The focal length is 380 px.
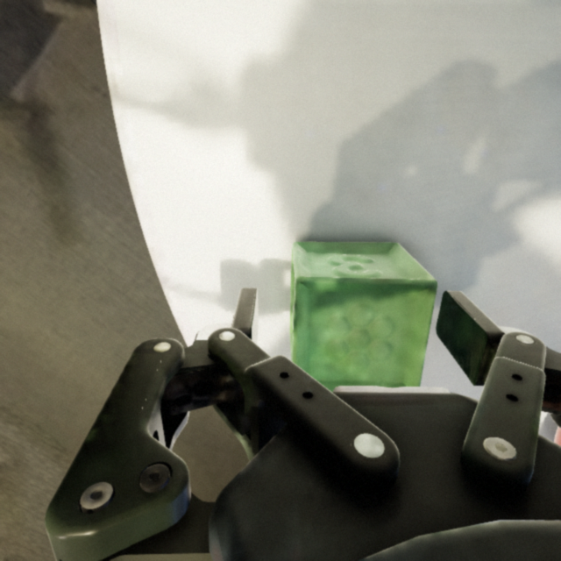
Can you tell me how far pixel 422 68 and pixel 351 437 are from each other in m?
0.158

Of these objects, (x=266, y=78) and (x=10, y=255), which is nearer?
(x=266, y=78)

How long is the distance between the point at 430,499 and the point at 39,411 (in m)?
1.870

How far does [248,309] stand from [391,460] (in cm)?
7.8

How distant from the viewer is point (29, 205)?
1.247 meters

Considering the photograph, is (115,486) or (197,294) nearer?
(115,486)

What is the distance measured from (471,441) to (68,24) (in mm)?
1390

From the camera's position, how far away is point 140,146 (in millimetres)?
175

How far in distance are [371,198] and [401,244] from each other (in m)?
0.029

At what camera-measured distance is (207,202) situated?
184 millimetres

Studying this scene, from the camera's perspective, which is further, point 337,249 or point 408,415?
point 337,249

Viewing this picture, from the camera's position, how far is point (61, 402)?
1541 millimetres

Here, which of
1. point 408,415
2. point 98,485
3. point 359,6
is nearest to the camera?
point 98,485

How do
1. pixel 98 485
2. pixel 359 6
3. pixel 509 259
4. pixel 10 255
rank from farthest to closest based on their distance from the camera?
1. pixel 10 255
2. pixel 509 259
3. pixel 359 6
4. pixel 98 485

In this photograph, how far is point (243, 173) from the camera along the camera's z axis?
0.588 ft

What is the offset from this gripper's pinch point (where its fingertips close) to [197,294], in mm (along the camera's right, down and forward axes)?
(-74, -1, 30)

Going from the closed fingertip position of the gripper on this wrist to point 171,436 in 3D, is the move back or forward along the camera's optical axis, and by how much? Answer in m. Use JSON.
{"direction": "back", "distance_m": 0.064}

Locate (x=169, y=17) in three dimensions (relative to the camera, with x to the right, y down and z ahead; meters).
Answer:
(-0.046, -0.109, 0.156)

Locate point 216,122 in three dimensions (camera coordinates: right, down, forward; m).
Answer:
(-0.029, -0.071, 0.171)

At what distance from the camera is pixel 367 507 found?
69 millimetres

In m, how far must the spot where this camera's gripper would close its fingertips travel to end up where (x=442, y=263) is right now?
0.062

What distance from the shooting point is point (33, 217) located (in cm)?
126.2

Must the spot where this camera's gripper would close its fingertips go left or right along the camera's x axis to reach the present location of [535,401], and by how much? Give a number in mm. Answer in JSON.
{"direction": "right", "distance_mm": 28}

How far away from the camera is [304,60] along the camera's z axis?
0.531ft

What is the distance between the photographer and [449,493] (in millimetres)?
71

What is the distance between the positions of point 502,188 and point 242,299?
0.136 meters

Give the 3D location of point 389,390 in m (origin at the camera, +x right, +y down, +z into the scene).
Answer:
(0.029, 0.029, 0.099)
